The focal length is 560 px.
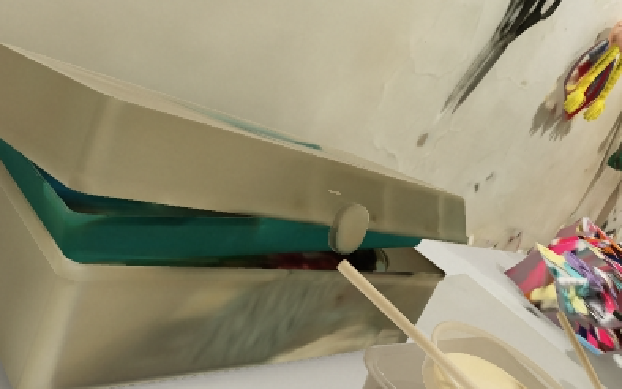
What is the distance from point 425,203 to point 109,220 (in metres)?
0.189

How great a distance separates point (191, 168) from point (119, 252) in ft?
0.173

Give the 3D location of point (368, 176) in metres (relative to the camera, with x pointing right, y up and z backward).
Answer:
(0.032, 0.010, -0.304)

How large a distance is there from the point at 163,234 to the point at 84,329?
0.051 m

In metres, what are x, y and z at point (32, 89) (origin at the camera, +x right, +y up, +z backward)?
(-0.109, 0.041, -0.239)

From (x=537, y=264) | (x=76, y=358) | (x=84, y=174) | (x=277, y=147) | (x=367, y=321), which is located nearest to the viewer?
(x=84, y=174)

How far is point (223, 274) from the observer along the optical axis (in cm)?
25.4

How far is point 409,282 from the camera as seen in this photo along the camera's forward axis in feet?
1.209

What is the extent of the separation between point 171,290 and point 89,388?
0.168 ft

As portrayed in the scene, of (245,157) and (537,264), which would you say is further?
(537,264)

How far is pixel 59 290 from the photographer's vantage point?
21.2 centimetres

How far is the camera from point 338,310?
0.330m

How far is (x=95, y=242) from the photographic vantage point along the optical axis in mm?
238

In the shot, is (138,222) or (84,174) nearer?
(84,174)

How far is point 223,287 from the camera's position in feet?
0.852

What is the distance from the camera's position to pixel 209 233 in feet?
0.893

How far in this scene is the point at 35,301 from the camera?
22.1cm
